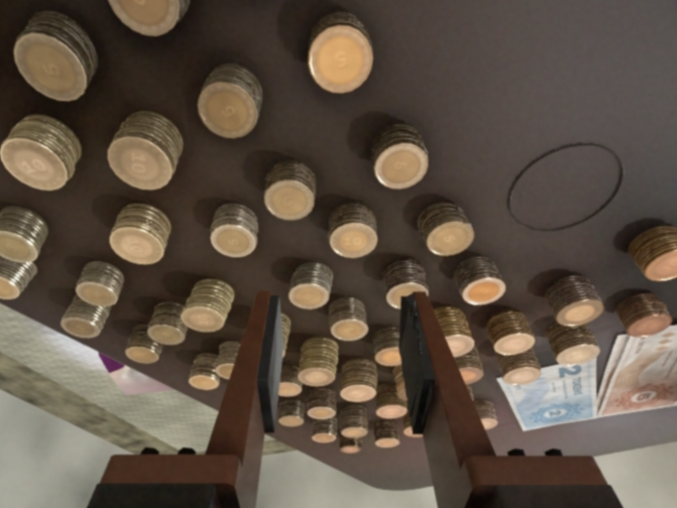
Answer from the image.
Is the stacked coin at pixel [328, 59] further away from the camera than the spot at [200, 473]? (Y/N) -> Y
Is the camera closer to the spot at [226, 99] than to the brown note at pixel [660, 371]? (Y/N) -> Y
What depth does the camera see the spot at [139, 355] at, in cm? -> 30.0 centimeters
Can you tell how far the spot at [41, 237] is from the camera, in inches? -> 9.1 inches
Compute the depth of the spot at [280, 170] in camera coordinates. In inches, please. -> 8.1 inches
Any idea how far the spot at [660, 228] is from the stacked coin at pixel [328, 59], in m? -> 0.217 meters
